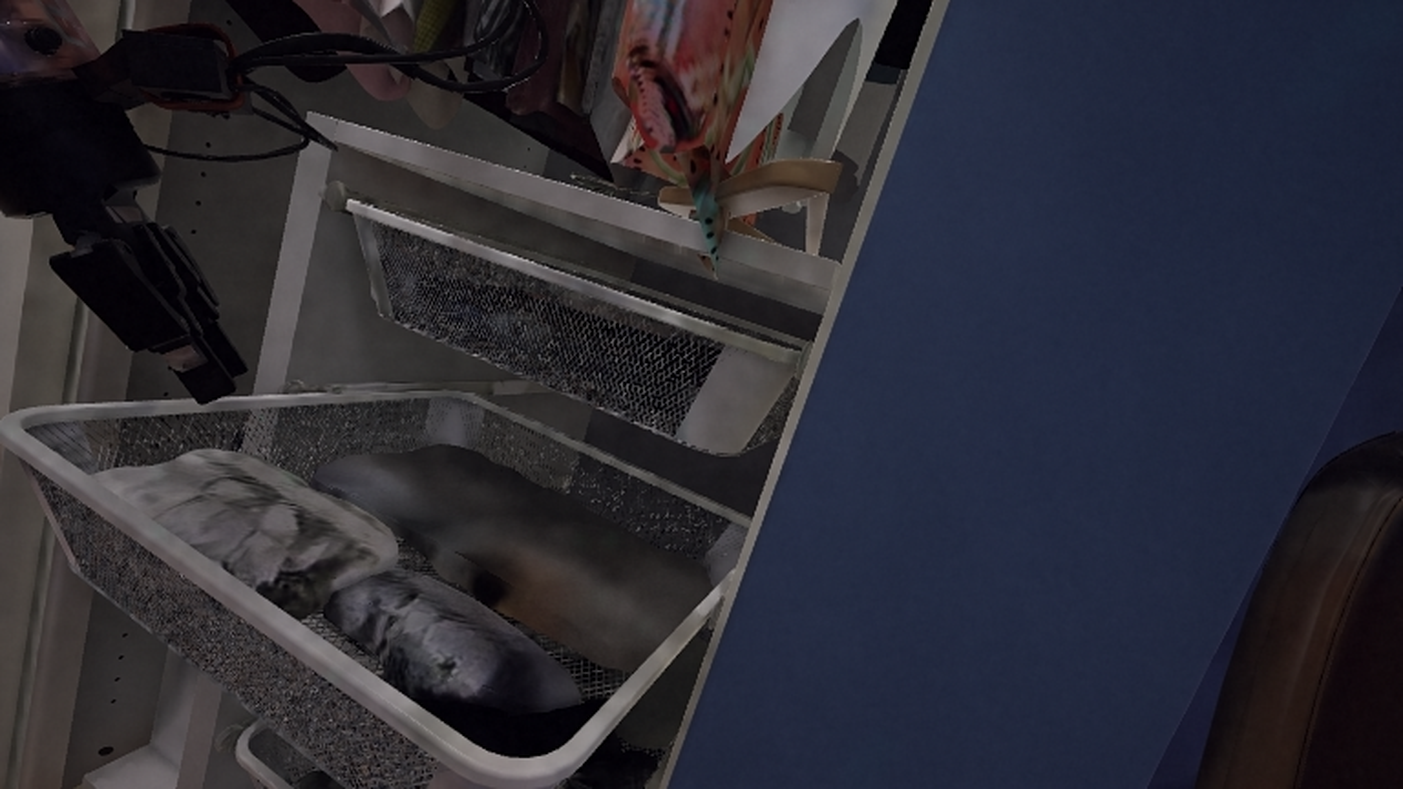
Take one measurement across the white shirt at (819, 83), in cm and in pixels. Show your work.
True size ≈ 5.2 cm
Endpoints: (754, 64), (858, 95)
Size in the image = √((858 - 754)² + (95 - 64)²) = 109 px
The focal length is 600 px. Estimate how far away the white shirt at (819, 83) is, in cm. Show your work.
Distance = focal length × true size / size in the image = 600 × 5.2 / 109 = 28.6 cm
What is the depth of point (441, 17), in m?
0.561
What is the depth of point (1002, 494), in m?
0.194
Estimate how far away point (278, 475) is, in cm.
47.9
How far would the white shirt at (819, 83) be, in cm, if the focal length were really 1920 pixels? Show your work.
Distance = focal length × true size / size in the image = 1920 × 5.2 / 109 = 91.6 cm
